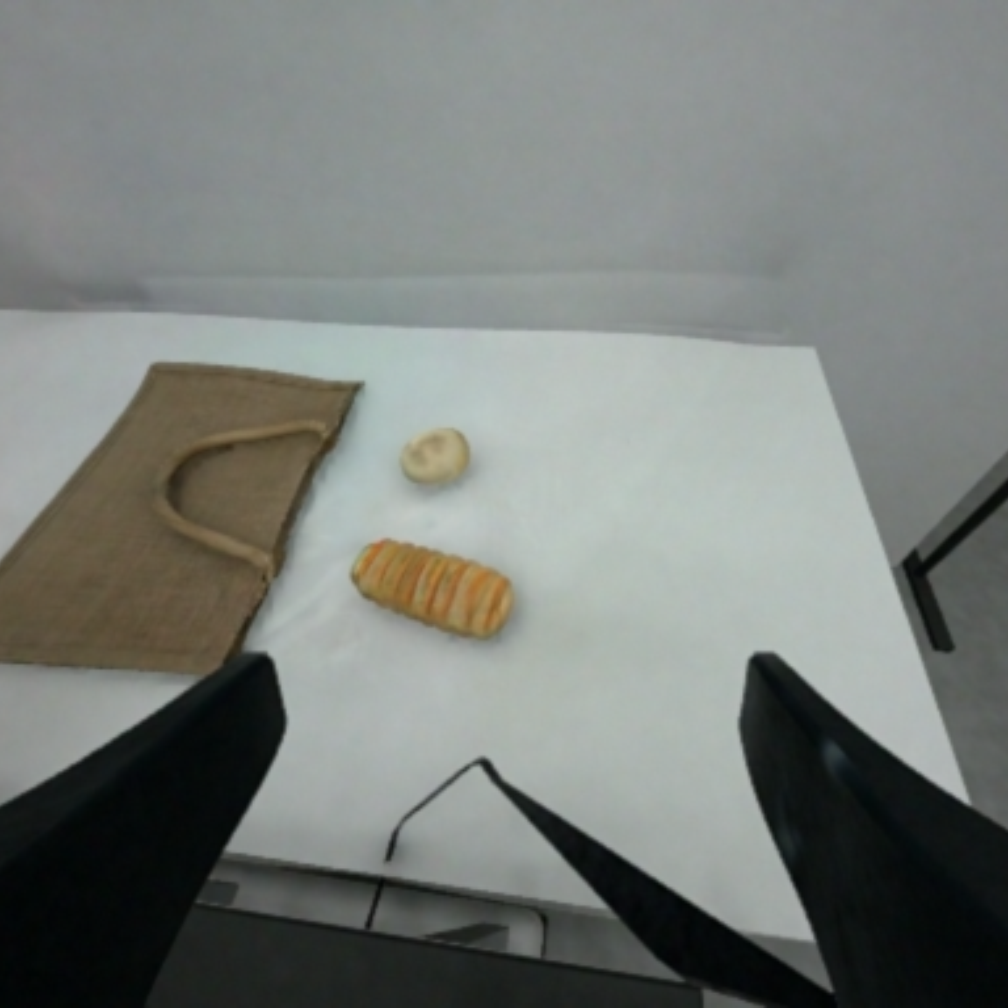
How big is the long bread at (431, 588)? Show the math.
Physical size ≈ 15.0 cm
Opposite edges: (352, 565), (511, 611)
Apparent size = sqrt((511 - 352)^2 + (611 - 565)^2) = 166 px
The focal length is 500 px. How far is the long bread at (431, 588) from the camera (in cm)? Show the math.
Depth = focal length * physical size / apparent size = 500 * 15.0 / 166 = 45.2 cm
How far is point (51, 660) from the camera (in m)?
0.42
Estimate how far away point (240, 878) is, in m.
0.74
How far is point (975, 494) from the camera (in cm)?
145.9
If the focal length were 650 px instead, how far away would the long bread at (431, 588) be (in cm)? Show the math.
Depth = focal length * physical size / apparent size = 650 * 15.0 / 166 = 58.7 cm
